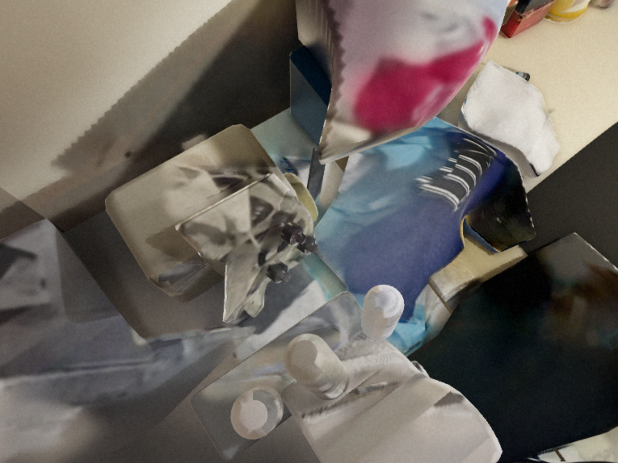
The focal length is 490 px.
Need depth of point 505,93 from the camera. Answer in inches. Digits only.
30.2
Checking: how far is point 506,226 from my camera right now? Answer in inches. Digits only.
28.6
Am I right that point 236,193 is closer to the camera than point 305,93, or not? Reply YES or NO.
YES
